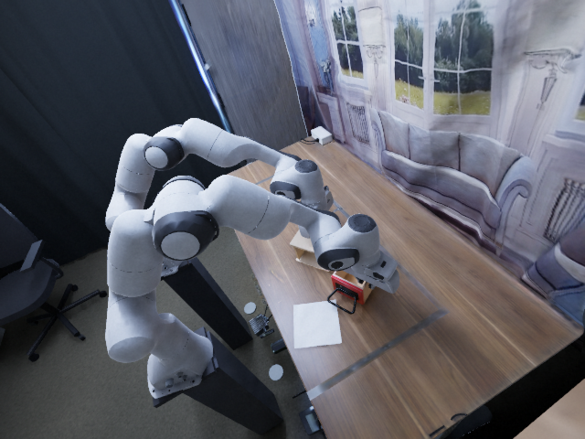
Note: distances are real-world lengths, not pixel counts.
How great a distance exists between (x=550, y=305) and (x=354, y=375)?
0.608 m

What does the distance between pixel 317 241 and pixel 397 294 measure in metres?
0.394

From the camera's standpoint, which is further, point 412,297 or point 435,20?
point 412,297

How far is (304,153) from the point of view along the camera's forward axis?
168.9 cm

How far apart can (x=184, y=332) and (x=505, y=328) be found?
0.929m

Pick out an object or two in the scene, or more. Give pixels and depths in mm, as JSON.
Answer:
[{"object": "white power outlet box", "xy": [325, 136], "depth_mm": 1670}, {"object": "white paper towel", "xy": [309, 332], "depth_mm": 949}]

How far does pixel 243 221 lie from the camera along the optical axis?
0.599 meters

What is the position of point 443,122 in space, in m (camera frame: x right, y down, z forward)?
(0.455, -0.293, 0.871)

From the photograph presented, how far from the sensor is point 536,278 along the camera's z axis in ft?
2.709

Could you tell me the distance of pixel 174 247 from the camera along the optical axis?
0.525 metres

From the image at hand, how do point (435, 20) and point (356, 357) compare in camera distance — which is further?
point (356, 357)

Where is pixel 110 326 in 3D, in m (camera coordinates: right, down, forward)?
(-0.415, 0.245, 0.660)

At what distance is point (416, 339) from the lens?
86.2 cm

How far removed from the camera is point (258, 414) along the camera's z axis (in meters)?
1.338

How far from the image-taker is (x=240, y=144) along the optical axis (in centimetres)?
92.2

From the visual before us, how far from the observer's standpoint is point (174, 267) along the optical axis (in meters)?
1.266

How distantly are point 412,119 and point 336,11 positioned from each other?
0.520 meters

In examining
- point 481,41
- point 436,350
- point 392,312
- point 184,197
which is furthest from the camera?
point 392,312
